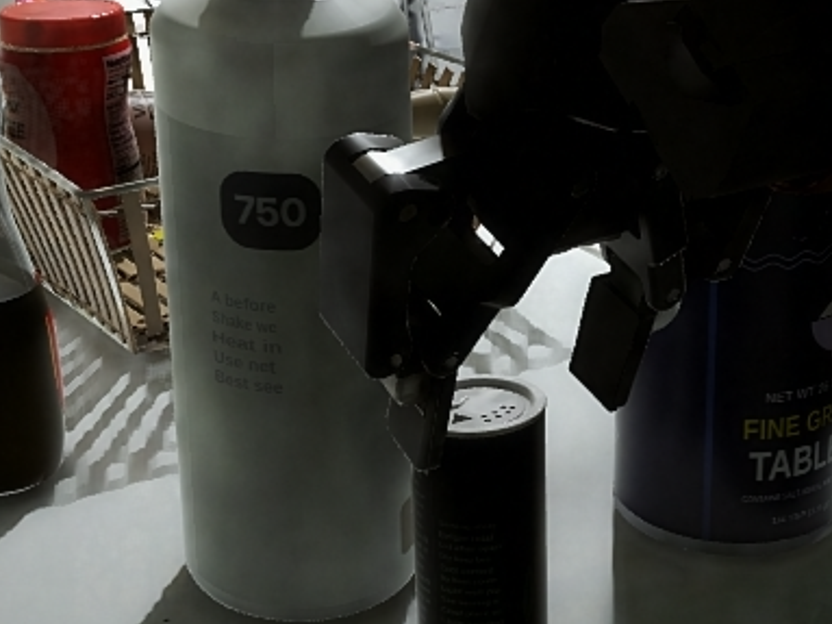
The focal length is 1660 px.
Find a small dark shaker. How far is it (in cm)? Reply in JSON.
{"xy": [463, 512], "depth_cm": 48.6}
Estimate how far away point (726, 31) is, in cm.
31.1
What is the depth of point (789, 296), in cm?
55.7
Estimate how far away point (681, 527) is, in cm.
58.6
